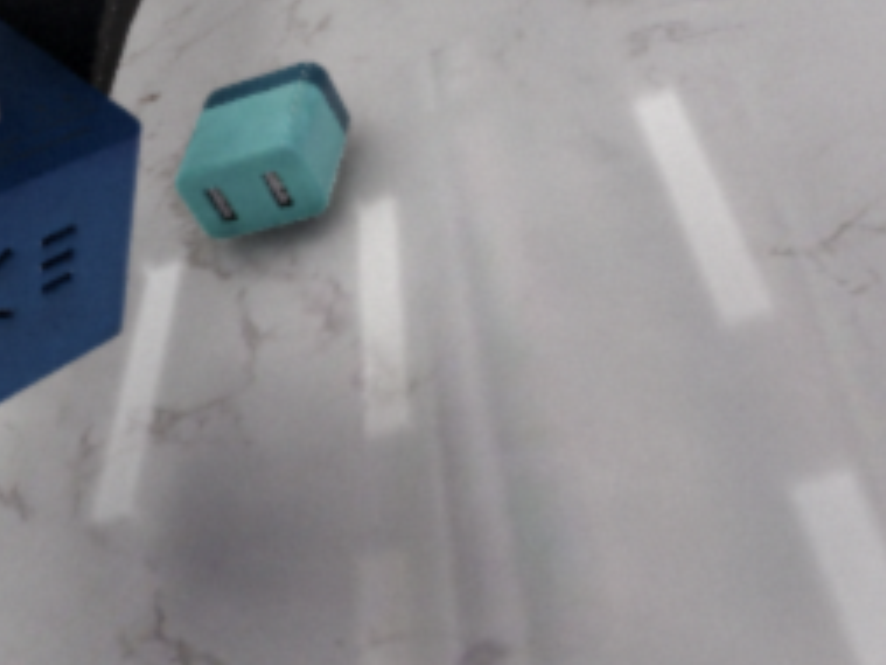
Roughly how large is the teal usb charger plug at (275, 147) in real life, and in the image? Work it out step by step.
Physical size ≈ 5.3 cm
Edges: (178, 173), (349, 128)
Size in the image = √((349 - 178)² + (173 - 128)²) = 177 px
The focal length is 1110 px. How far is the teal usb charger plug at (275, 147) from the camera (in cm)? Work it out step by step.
Distance from the camera = focal length × physical size / size in the image = 1110 × 5.3 / 177 = 33.2 cm
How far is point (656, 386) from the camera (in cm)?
22.1
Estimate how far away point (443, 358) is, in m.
0.252
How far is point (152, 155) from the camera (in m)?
0.388
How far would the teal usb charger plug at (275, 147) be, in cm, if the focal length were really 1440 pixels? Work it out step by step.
Distance from the camera = focal length × physical size / size in the image = 1440 × 5.3 / 177 = 43.1 cm
